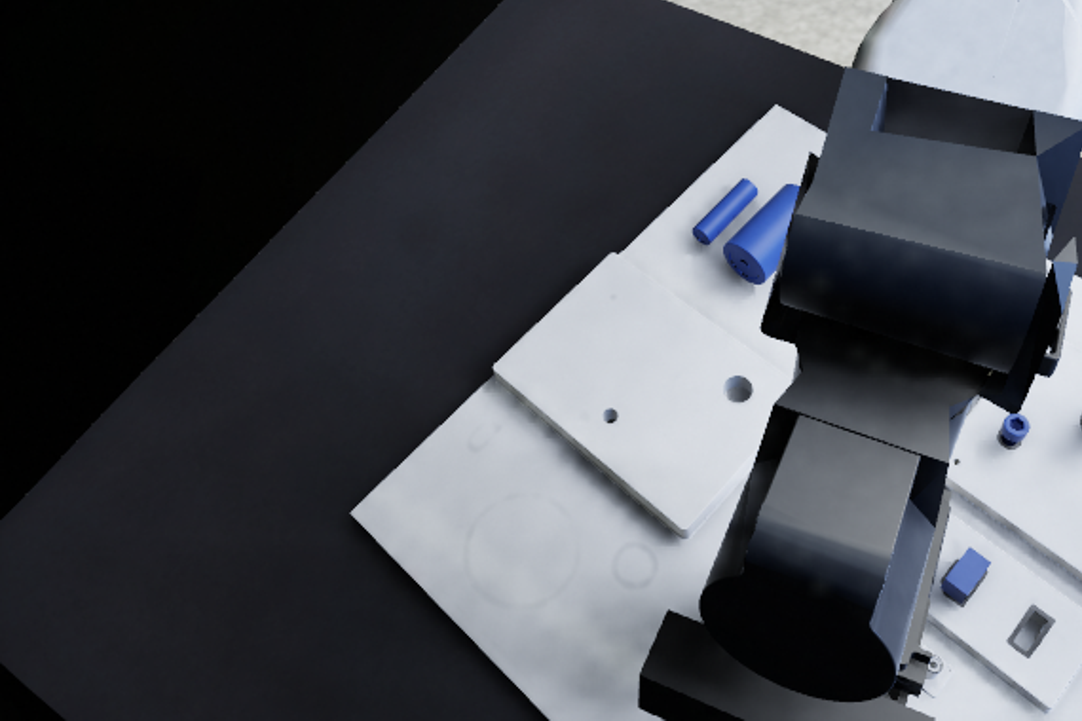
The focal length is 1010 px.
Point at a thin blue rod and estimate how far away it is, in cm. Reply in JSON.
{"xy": [731, 203], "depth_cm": 63.8}
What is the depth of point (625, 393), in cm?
57.4
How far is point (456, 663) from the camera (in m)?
0.524
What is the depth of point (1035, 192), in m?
0.266
